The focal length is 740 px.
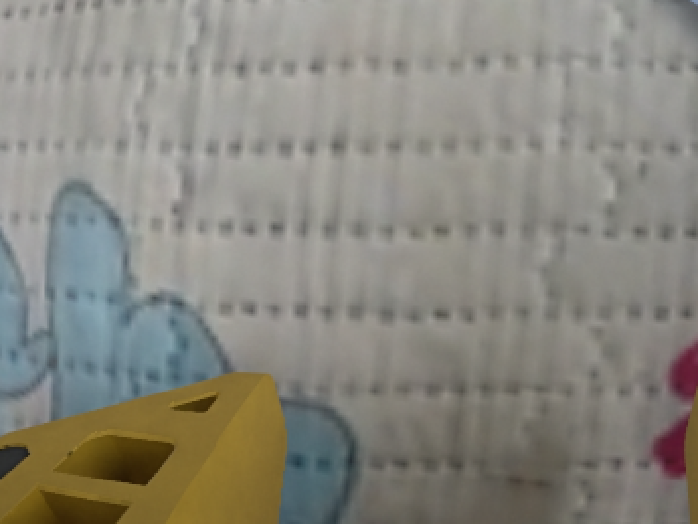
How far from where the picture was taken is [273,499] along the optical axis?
3.80 inches

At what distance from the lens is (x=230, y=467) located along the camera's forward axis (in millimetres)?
81

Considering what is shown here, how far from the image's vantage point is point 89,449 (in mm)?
77

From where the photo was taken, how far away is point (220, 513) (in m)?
0.08
